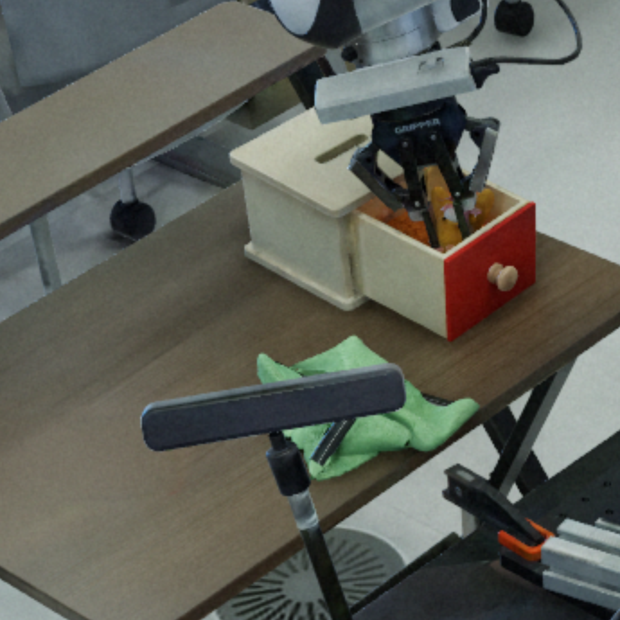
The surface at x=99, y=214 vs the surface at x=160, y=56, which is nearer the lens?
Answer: The surface at x=160, y=56, it seems.
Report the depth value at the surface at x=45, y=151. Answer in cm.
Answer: Depth: 258 cm.
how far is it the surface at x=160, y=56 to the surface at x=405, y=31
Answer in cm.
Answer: It's about 41 cm.
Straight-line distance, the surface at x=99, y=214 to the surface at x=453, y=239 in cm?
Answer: Around 172 cm, point to point.
